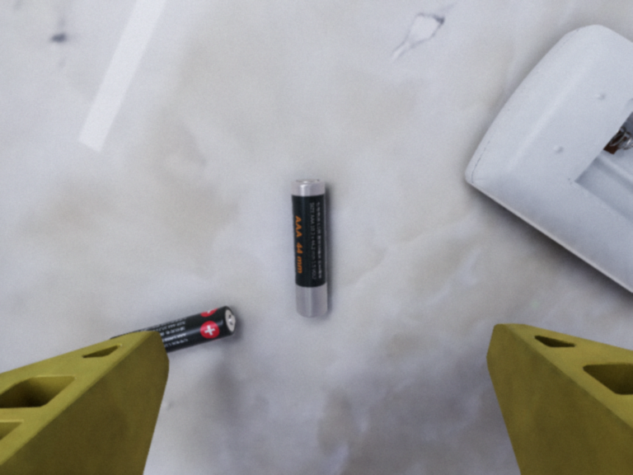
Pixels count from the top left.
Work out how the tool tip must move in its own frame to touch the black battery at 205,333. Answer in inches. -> left by 1.5 inches, then down by 0.8 inches, then forward by 0.9 inches
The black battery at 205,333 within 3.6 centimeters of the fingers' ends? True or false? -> false
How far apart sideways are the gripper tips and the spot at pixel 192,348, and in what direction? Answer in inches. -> left by 1.9 inches
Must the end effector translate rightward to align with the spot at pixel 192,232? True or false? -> false
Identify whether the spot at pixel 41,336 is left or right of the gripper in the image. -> left
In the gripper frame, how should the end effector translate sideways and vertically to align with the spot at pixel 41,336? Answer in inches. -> left by 4.0 inches, then down by 1.2 inches
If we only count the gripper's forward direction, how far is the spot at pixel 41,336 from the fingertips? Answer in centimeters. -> 3.1 centimeters
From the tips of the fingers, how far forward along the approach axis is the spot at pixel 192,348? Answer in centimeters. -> 2.9 centimeters
